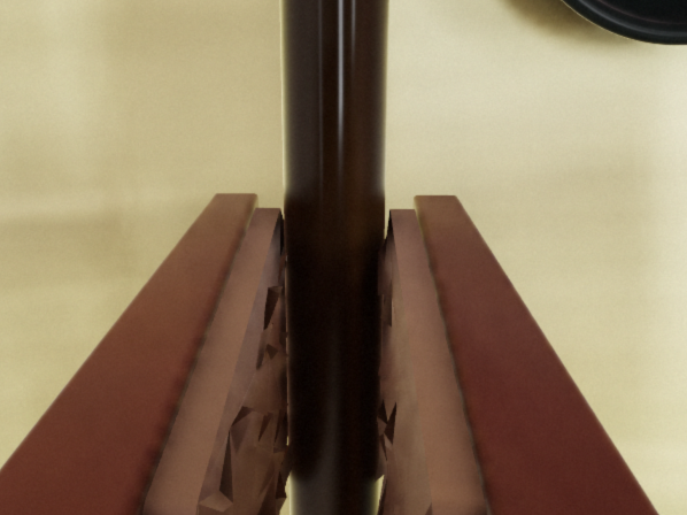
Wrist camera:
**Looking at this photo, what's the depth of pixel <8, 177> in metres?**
0.134

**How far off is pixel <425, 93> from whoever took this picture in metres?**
0.129

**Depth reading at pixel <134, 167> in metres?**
0.134

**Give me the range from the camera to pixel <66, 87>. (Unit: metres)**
0.130

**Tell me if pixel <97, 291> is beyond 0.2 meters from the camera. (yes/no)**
no

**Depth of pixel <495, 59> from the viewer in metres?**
0.128

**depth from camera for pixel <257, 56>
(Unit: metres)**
0.128

